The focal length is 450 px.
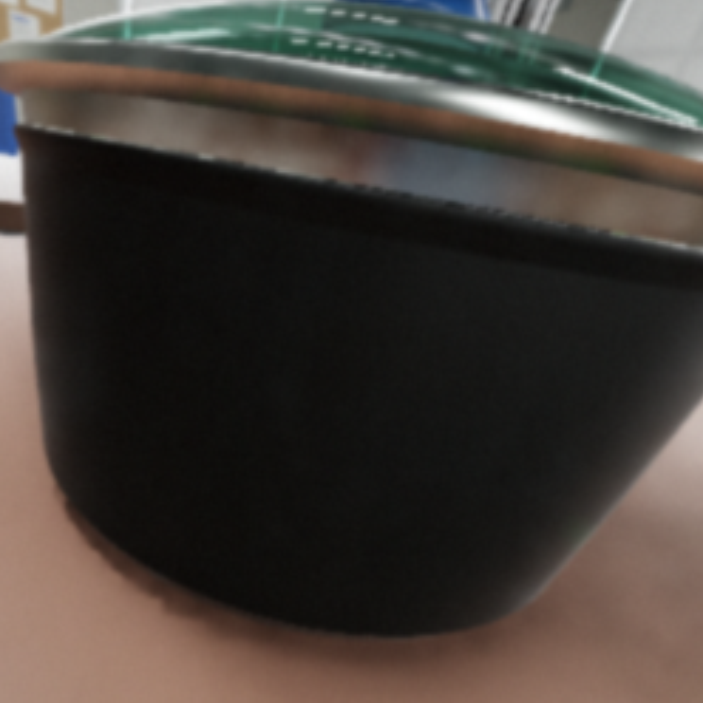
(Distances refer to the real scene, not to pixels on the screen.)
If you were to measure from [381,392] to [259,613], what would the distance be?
0.050 metres

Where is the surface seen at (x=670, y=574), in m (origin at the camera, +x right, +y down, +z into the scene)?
(0.093, 0.072, 0.161)

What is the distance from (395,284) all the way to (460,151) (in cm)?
1.4

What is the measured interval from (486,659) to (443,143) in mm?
101

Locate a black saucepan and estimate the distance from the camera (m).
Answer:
(177, 381), 0.067 m

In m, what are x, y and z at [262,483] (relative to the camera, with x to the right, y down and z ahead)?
(-0.015, 0.021, 0.069)

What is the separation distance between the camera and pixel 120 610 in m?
0.076

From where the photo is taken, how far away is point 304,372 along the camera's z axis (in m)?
0.064

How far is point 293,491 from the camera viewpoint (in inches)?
2.72

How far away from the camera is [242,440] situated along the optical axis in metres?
0.067

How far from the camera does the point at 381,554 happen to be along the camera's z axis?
0.247 ft

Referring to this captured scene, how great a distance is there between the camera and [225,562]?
2.92 inches

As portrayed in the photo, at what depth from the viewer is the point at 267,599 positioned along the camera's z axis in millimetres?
77

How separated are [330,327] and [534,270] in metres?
0.023

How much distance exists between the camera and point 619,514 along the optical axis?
190 millimetres
